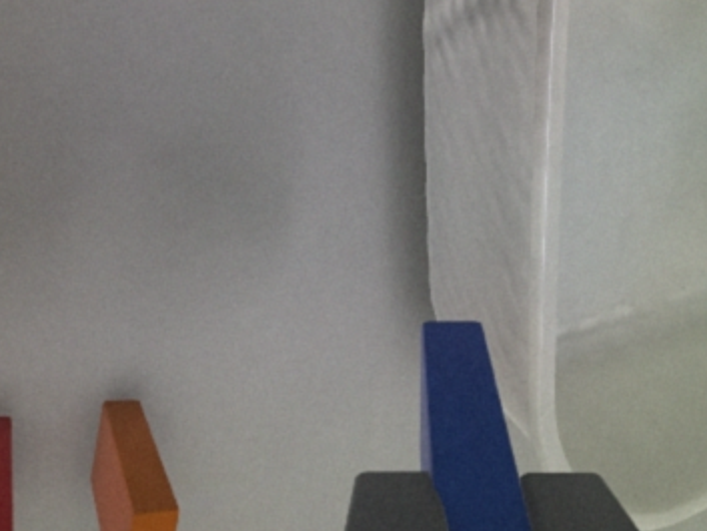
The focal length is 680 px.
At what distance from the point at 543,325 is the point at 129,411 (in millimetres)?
90

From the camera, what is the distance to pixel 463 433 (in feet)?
0.211

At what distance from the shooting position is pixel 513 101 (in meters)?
0.119

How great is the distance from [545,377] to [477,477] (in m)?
0.069

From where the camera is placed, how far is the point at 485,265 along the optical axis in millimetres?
141

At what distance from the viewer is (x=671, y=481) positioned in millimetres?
162

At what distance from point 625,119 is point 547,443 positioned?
0.362 feet

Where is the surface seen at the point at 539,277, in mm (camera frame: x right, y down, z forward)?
(32, 2, 116)

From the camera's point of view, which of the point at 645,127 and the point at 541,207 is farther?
the point at 645,127

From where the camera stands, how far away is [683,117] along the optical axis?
205 mm

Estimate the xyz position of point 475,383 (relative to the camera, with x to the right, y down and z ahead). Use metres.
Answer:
(0.013, 0.012, 0.072)

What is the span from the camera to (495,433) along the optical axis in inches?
2.52

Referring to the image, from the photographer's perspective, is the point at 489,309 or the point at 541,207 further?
the point at 489,309

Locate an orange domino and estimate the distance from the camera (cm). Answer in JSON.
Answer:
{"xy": [135, 473], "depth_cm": 12.9}

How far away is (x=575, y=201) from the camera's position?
0.194 metres

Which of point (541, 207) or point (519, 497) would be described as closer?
point (519, 497)

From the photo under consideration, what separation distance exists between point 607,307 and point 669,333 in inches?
1.00

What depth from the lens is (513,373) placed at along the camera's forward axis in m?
0.137
